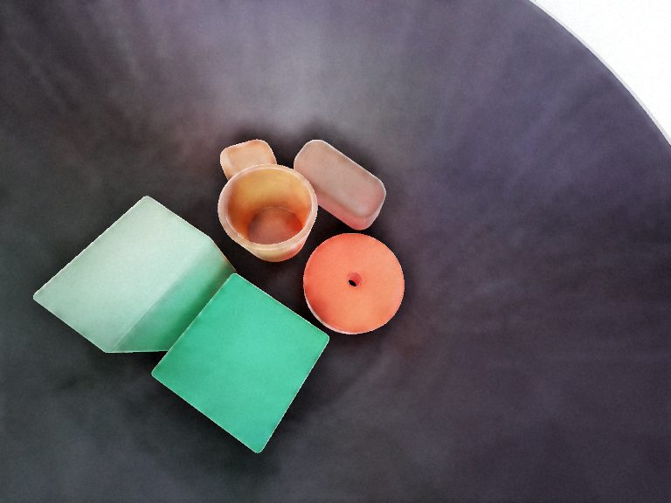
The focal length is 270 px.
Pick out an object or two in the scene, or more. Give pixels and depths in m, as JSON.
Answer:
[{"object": "pale green block", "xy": [176, 262], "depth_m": 0.065}, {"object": "orange cup", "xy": [269, 226], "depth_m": 0.105}, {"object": "pinkish-beige rounded block", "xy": [314, 162], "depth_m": 0.090}, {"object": "red spool", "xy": [349, 317], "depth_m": 0.087}]

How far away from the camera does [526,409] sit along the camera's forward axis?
65 mm

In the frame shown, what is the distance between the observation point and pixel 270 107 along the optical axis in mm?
106

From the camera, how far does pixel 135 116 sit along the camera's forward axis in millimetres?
92

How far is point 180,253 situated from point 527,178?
0.318ft

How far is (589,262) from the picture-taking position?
0.214 ft

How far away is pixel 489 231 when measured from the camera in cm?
8.8

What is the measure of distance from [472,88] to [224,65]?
0.084 m

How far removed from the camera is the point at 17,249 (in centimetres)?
7.6

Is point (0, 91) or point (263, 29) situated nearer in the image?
point (0, 91)

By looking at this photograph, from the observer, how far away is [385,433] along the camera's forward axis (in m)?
0.080

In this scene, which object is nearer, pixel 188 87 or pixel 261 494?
pixel 261 494

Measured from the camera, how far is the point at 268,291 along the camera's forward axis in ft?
0.324

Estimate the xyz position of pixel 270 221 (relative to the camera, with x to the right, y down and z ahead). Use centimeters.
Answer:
(-2.6, -1.2, 10.5)

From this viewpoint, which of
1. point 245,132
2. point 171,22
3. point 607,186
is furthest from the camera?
point 245,132

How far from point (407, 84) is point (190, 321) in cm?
10.7

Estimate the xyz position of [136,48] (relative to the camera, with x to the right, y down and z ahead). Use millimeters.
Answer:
(-62, -63, 83)

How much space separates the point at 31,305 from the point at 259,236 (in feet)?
0.218
